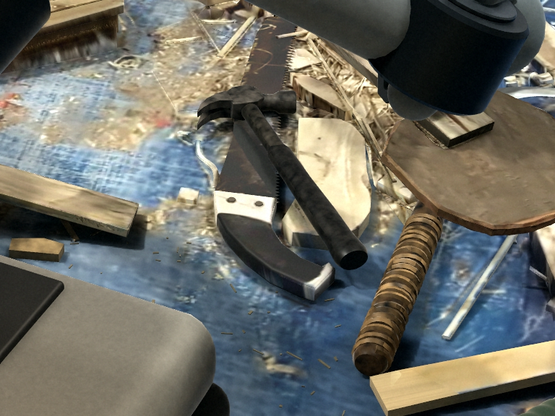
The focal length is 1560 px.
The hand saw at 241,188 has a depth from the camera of 1.76 m.
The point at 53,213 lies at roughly 1.67 m from the camera.
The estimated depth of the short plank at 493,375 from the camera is 1.51 m.
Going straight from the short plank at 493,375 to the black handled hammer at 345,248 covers 0.22 m.
